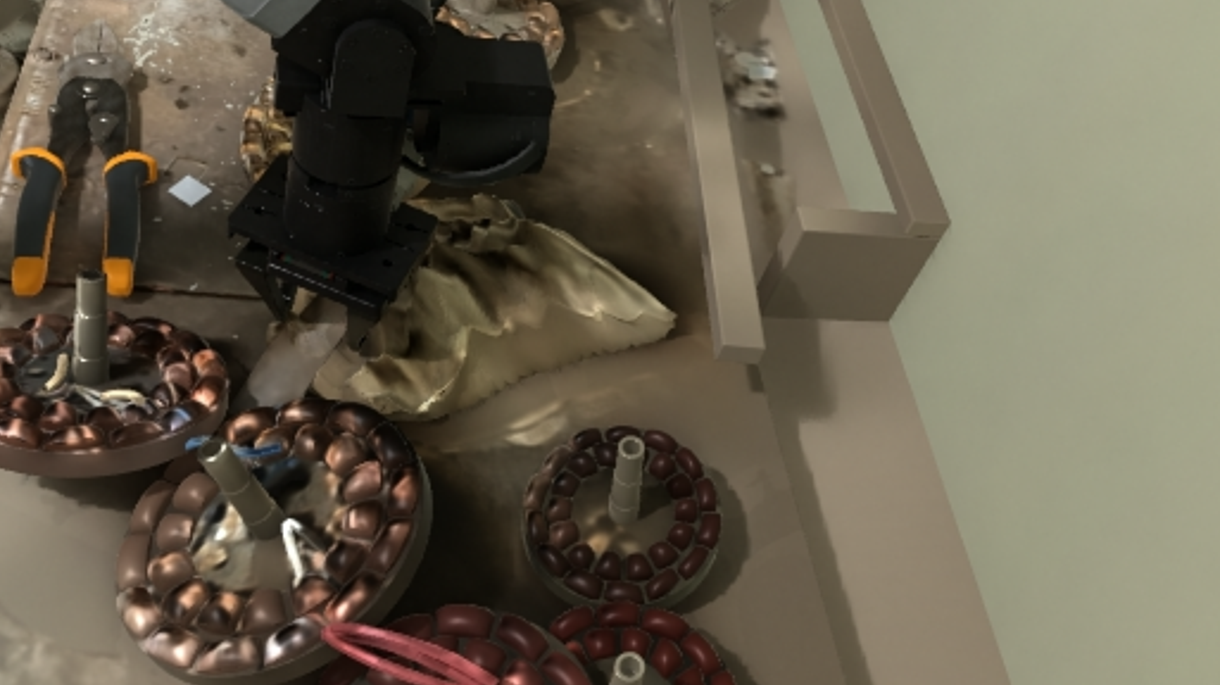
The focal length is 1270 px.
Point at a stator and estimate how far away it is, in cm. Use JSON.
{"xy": [579, 545], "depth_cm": 72.3}
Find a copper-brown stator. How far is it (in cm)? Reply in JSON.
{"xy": [288, 484], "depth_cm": 67.3}
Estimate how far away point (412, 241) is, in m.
0.72
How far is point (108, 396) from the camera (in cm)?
66.0
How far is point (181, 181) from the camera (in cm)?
85.6
